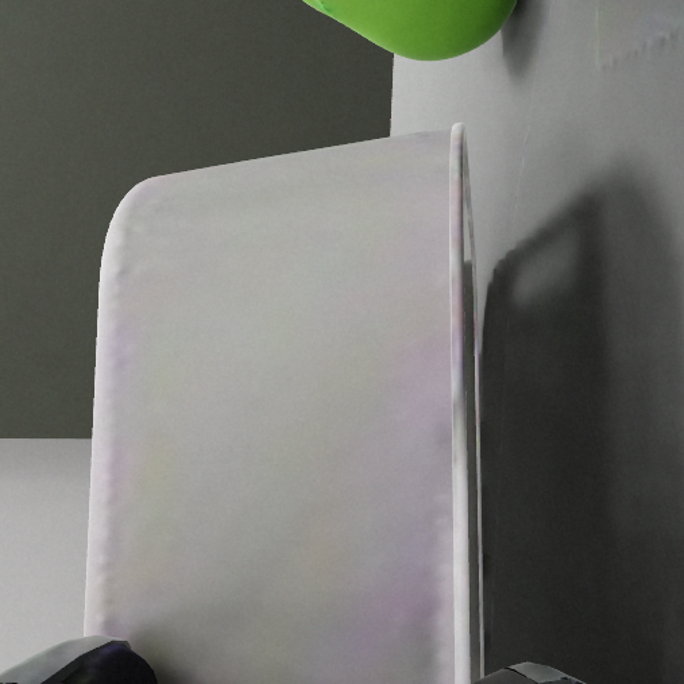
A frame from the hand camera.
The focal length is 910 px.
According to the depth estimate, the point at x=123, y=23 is one hundred fifty-seven centimetres from the camera.
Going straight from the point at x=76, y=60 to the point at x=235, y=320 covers one hundred fifty-three centimetres.
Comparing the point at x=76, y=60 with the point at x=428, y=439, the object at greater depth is the point at x=76, y=60.
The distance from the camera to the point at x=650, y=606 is twenty centimetres.
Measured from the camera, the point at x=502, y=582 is thirty-five centimetres away.
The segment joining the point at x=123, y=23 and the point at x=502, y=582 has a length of one hundred forty-five centimetres.
